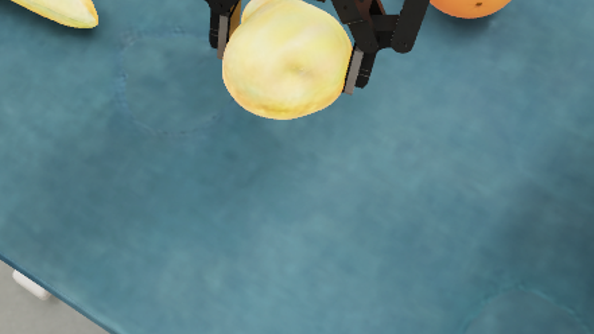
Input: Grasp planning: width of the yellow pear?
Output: 2.9 inches
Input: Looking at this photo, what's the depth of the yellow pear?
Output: 17.7 inches
